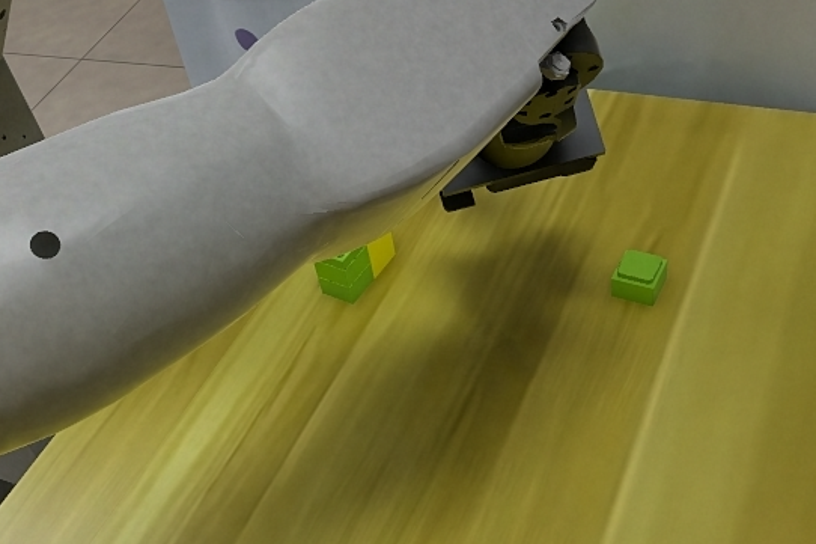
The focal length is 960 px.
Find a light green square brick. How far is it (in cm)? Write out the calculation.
Location: (634, 268)
Endpoints: (633, 301), (645, 253)
Apparent size = √((645 − 633)² + (301 − 253)²) = 49 px
Actual size ≈ 3.7 cm
Depth = focal length × actual size ÷ apparent size = 960 × 3.7 ÷ 49 = 72.5 cm
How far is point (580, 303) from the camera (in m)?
0.726
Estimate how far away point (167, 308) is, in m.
0.360
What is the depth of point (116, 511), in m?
0.680
